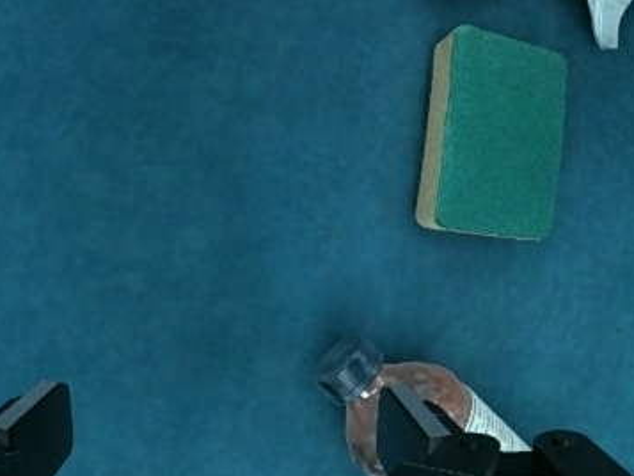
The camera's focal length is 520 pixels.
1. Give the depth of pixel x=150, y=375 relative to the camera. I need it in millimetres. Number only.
258
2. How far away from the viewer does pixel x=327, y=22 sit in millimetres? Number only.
258
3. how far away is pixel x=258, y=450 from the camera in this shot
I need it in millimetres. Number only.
268
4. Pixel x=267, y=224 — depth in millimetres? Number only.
261
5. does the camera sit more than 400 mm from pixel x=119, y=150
no
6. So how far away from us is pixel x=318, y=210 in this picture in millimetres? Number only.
264
